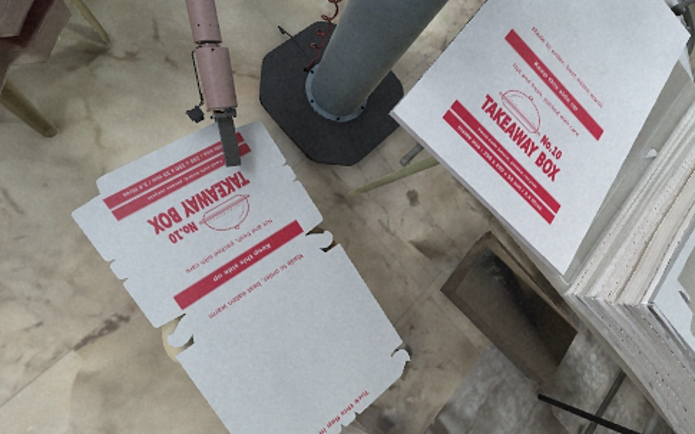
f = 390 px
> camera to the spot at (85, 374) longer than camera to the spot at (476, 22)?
yes
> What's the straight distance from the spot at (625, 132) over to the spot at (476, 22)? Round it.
36 cm
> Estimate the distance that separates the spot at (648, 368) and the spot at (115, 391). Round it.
121 cm
